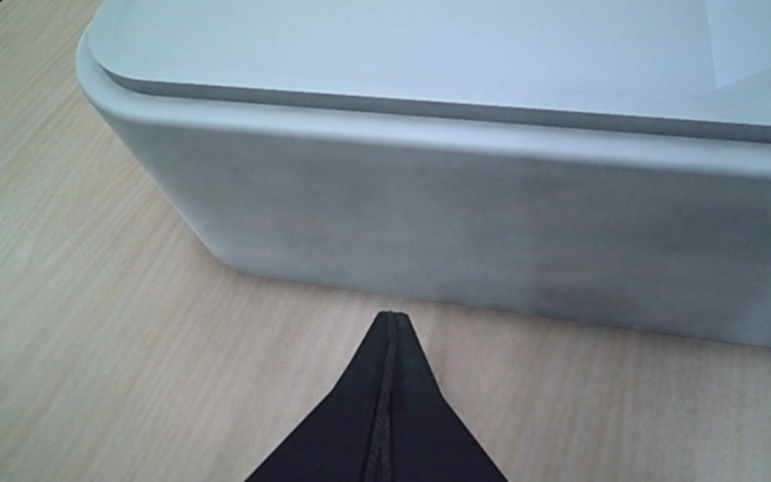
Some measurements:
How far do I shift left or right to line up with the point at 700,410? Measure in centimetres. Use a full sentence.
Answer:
The off-center distance of the point at 700,410 from the gripper centerline is 9.1 cm to the right.
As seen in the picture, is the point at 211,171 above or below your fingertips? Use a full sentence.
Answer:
The point at 211,171 appears above the fingertips in the picture.
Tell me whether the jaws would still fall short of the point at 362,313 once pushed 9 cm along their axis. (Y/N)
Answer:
N.
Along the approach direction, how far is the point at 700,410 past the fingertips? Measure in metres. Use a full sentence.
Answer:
The gripper's remaining advance to be level with the point at 700,410 is 0.009 m.
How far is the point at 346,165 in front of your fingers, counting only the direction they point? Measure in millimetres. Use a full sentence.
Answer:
Counting only the direction the gripper points, the point at 346,165 is ahead of the jaw tips by 13 mm.
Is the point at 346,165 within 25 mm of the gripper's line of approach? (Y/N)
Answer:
N.
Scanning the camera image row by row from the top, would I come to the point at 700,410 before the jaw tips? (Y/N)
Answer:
N.
